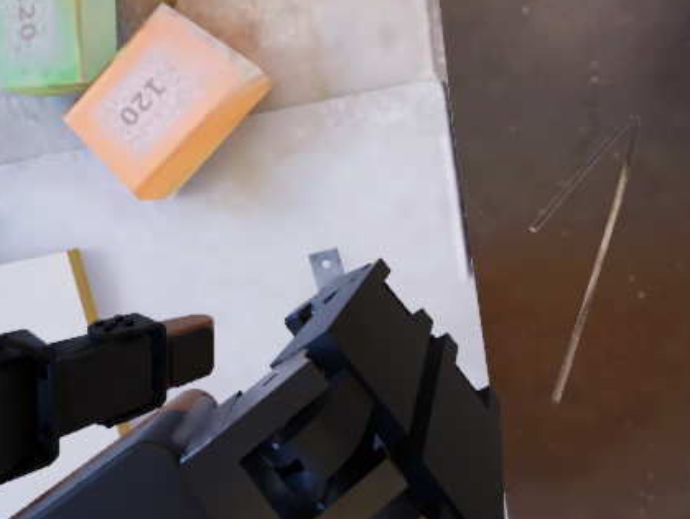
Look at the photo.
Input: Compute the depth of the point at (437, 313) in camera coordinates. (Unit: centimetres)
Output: Estimated at 26.1 centimetres.
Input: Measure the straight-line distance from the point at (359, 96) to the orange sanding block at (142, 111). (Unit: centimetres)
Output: Around 11.7 centimetres.
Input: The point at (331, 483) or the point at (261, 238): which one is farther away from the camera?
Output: Farther: the point at (261, 238)
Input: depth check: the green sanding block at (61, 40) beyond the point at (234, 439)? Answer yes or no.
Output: yes
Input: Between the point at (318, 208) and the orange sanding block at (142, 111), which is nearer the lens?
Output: Looks like the orange sanding block at (142, 111).
